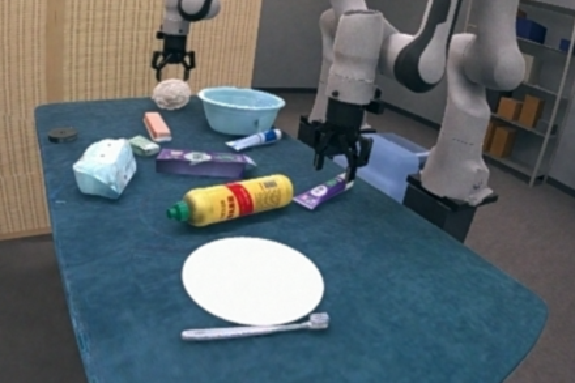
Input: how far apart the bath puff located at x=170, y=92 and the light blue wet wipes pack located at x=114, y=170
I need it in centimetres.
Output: 62.0
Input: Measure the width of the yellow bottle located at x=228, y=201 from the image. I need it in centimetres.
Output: 5.7
